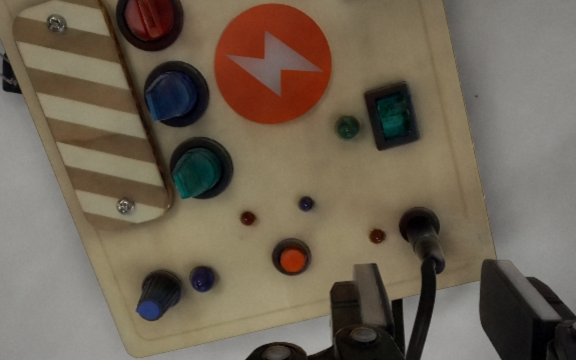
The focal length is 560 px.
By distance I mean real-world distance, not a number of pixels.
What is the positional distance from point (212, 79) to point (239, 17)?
0.076ft

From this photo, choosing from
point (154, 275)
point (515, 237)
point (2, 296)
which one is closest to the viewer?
point (154, 275)

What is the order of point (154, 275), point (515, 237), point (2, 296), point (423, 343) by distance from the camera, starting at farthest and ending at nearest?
1. point (2, 296)
2. point (515, 237)
3. point (154, 275)
4. point (423, 343)

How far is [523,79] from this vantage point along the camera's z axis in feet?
0.72

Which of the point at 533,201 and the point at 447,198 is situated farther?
the point at 533,201

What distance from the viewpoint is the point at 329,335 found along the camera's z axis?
254 millimetres

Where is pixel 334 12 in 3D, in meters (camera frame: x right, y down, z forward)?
(0.015, -0.056, 0.186)

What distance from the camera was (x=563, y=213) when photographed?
23.3 cm

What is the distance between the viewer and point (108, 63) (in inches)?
7.48

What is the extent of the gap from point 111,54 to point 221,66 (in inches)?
1.48

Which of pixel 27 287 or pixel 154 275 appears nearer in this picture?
pixel 154 275

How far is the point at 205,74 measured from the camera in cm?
19.4

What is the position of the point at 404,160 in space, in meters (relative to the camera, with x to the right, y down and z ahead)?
(0.041, -0.007, 0.199)

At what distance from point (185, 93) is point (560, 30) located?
0.471 ft

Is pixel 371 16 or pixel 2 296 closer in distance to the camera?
pixel 371 16

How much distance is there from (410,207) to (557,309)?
74 mm

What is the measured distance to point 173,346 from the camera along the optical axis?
225 mm

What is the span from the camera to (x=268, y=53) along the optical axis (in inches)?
7.52

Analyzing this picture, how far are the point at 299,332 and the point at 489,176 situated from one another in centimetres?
10.8

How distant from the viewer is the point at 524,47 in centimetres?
21.6

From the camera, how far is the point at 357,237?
8.19 inches

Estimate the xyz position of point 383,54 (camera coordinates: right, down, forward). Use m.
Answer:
(0.032, -0.043, 0.189)
